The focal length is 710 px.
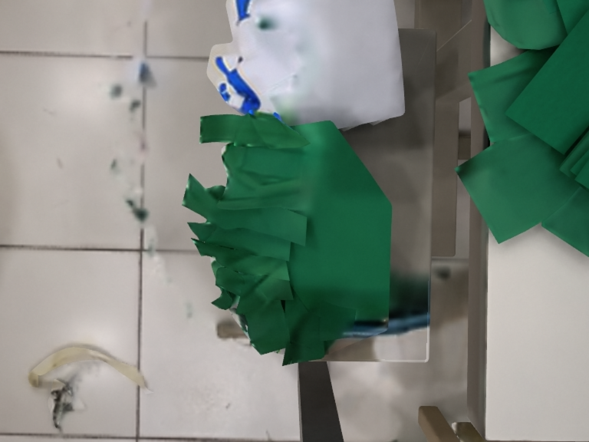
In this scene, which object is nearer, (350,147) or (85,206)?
(350,147)

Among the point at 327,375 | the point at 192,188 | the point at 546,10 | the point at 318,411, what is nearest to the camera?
the point at 546,10

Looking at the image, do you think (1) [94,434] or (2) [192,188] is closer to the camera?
(2) [192,188]

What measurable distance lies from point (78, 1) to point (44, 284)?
0.450 metres

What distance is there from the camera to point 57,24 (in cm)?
111.2

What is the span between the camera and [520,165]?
37.7 centimetres

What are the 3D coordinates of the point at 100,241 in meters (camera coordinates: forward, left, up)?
(1.131, 0.309, -0.032)

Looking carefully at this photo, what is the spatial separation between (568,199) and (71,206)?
90.2 centimetres

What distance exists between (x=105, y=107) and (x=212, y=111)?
6.62 inches

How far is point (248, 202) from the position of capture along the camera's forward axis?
72.4 cm

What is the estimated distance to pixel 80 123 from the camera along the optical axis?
1121 millimetres

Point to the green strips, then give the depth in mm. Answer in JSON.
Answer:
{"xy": [275, 281], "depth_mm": 773}

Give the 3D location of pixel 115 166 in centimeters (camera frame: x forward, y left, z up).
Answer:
(112.5, 28.4, 8.7)

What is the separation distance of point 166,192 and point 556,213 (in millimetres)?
826

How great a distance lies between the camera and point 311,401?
0.900 metres

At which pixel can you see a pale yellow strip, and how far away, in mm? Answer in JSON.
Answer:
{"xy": [130, 370], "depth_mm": 1141}

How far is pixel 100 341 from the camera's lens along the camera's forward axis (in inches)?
44.85

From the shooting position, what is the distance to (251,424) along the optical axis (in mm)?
1148

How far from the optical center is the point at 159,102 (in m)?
1.120
